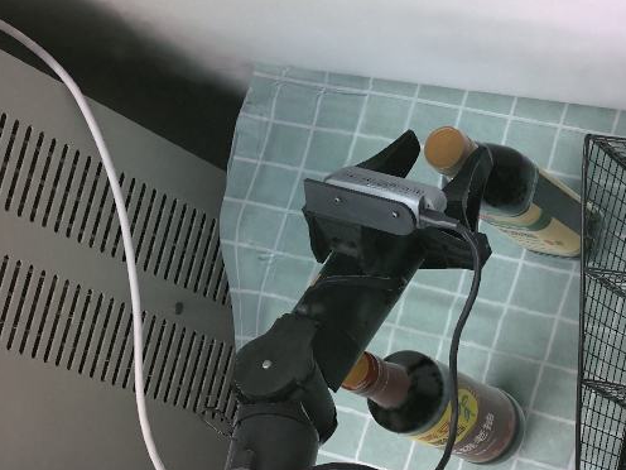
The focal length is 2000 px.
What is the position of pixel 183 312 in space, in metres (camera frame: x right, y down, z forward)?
(-0.119, 0.071, 1.840)

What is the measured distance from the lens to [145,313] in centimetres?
181.0

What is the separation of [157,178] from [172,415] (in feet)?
0.750

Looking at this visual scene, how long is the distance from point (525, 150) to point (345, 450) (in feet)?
0.961

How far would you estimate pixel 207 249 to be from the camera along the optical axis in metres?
1.879

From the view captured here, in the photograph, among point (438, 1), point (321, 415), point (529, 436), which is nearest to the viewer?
point (321, 415)

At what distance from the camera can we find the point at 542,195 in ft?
4.931

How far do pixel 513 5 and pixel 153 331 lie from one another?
1.772ft

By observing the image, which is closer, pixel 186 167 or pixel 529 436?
pixel 529 436

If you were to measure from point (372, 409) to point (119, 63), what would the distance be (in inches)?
25.12

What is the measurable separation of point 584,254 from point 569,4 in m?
0.175

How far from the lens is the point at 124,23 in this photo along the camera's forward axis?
1.808 metres

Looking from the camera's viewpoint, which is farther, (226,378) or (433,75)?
(226,378)

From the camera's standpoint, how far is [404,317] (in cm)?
168.1

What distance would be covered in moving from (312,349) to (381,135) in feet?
1.502

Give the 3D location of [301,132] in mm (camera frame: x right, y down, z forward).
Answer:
(-11, -92, 1780)

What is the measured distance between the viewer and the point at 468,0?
144.0 centimetres

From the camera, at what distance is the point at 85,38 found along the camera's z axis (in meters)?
1.916

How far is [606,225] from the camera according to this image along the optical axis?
5.295ft

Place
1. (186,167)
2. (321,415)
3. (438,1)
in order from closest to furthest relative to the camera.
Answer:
(321,415), (438,1), (186,167)

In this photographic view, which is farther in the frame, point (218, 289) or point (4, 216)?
point (218, 289)

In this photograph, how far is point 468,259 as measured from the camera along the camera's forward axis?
1356 mm

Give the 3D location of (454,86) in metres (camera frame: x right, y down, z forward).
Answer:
(0.122, -0.127, 1.707)
